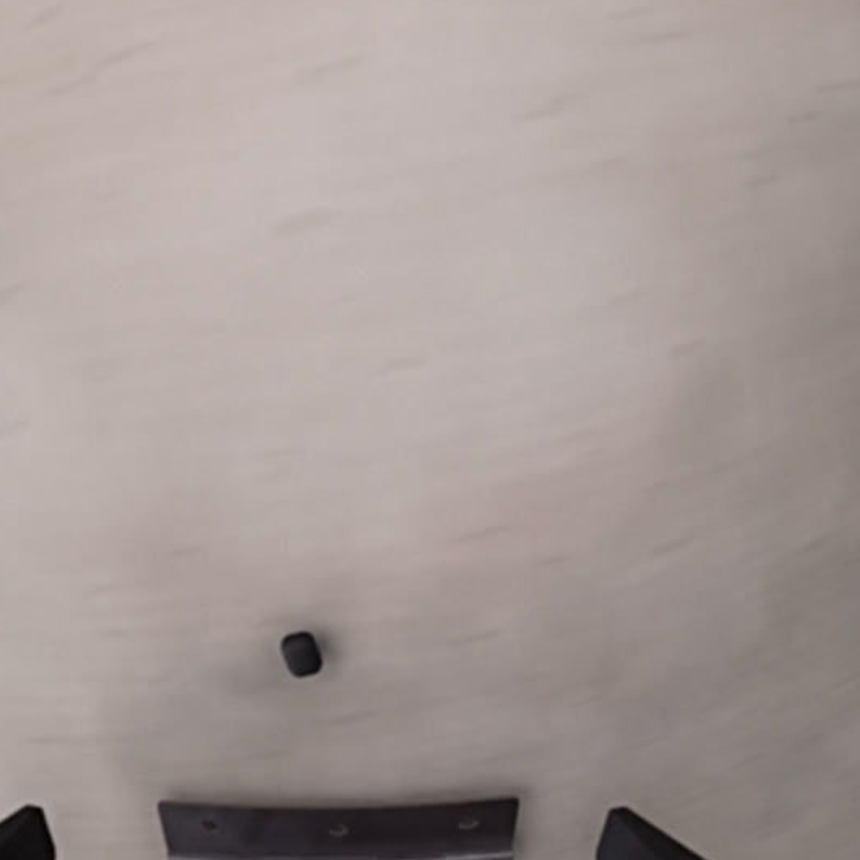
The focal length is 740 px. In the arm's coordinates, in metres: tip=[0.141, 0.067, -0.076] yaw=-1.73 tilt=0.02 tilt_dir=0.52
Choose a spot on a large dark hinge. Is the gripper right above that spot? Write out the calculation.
Large dark hinge: pixel (258, 836)
Going straight down, the gripper lands at: (327, 779)
Error right in the image ≈ -0.014 m
Error up in the image ≈ -0.015 m
Image right, in the arm's axes = (cos(yaw), sin(yaw)) = (cos(-1.73), sin(-1.73)) = (-0.159, -0.987)
Image up, in the arm's axes = (-sin(yaw), cos(yaw)) = (0.987, -0.159)
Move = error right × image right + error up × image up = -0.014 × (-0.159, -0.987) + (-0.015) × (0.987, -0.159) = (-0.013, 0.016) m
New position = tip + move = (0.141, 0.067) + (-0.013, 0.016) = (0.128, 0.083) m
Distance to move = √((-0.013)² + 0.016²) = 0.021 m
Lined up (within 0.02 m)? 0.021 ≥ 0.02, so no
